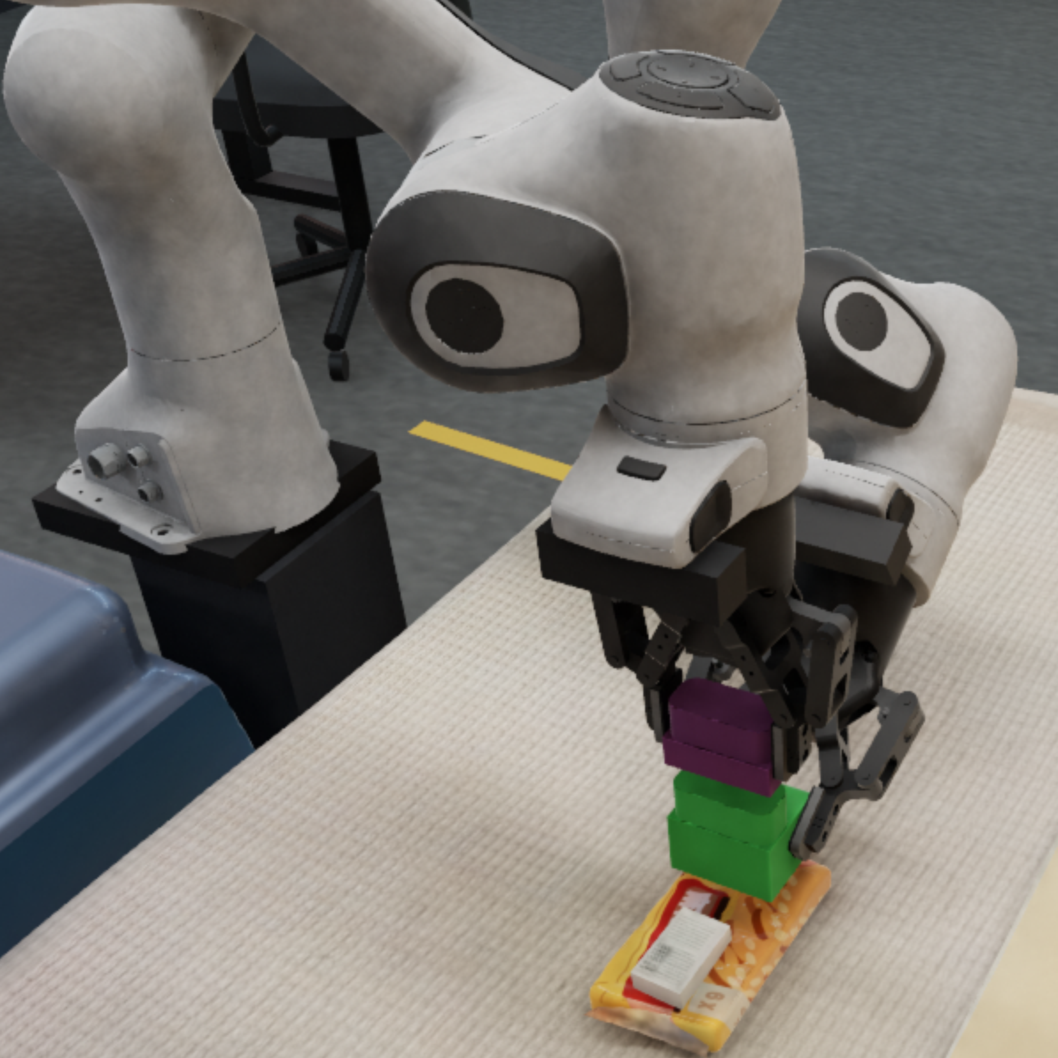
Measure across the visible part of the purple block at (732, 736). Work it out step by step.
Real size ≈ 5.6 cm
Endpoints: (669, 716), (770, 748)
Size in pixels = √((770 - 669)² + (748 - 716)²) = 106 px
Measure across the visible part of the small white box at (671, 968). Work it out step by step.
Real size ≈ 5.5 cm
Endpoints: (652, 997), (708, 917)
Size in pixels = √((708 - 652)² + (997 - 917)²) = 98 px
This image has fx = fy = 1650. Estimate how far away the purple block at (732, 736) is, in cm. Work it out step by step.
Depth = focal length × real size / size in pixels = 1650 × 5.6 / 106 = 87.2 cm
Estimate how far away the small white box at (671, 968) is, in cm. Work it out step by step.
Depth = focal length × real size / size in pixels = 1650 × 5.5 / 98 = 92.6 cm
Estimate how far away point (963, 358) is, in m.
0.939
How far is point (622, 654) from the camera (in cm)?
83.3
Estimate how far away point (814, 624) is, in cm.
77.0
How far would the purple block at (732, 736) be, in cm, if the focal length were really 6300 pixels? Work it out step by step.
Depth = focal length × real size / size in pixels = 6300 × 5.6 / 106 = 332.8 cm
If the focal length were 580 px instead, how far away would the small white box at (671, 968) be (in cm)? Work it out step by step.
Depth = focal length × real size / size in pixels = 580 × 5.5 / 98 = 32.6 cm
